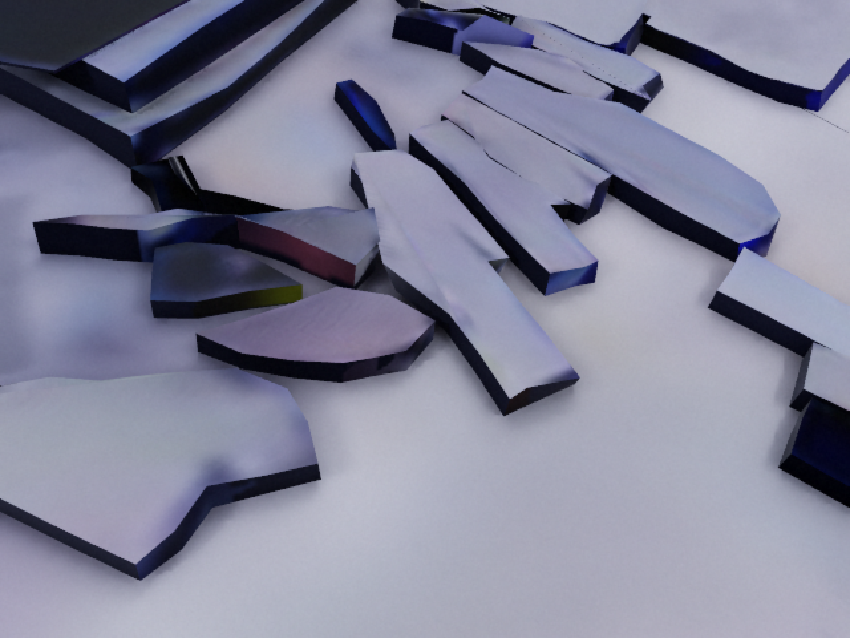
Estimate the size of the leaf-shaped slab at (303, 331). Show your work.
True size: about 14.8 cm
Endpoints: (228, 324), (428, 344)
Size in the image = sqrt((428 - 228)^2 + (344 - 324)^2) = 201 px
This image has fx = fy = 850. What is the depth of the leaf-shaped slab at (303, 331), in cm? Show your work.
Distance = focal length * true size / size in the image = 850 * 14.8 / 201 = 62.6 cm
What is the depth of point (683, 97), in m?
0.929
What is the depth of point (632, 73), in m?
0.906
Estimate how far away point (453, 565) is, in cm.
53.9
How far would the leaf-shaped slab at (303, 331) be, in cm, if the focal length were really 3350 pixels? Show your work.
Distance = focal length * true size / size in the image = 3350 * 14.8 / 201 = 246.7 cm
